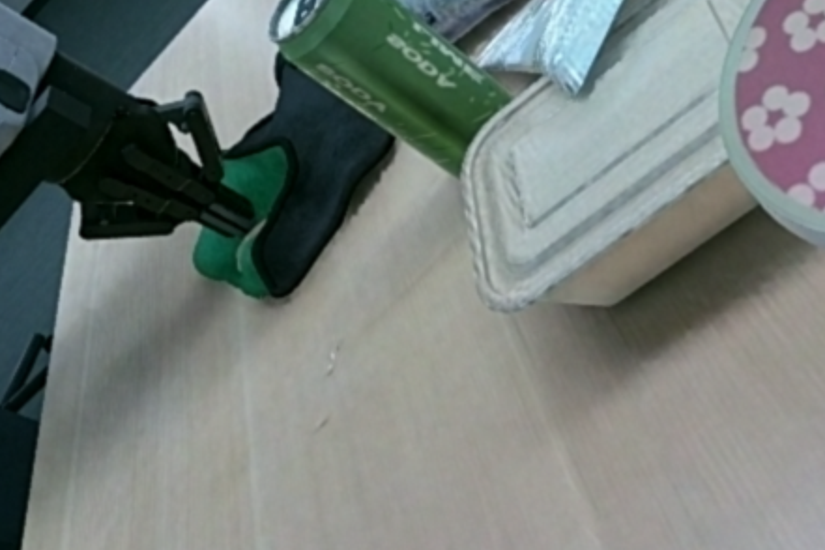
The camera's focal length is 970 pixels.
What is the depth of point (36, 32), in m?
0.581
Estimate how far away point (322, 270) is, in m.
0.629
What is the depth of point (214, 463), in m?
0.590
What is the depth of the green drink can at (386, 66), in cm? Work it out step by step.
Physical span ~ 5.7 cm
Edge pixels: (357, 109), (420, 19)
Span in pixels = sqrt((420 - 357)**2 + (109 - 19)**2) = 110 px
Distance from the camera = focal length * physical span / span in pixels = 970 * 5.7 / 110 = 50.3 cm
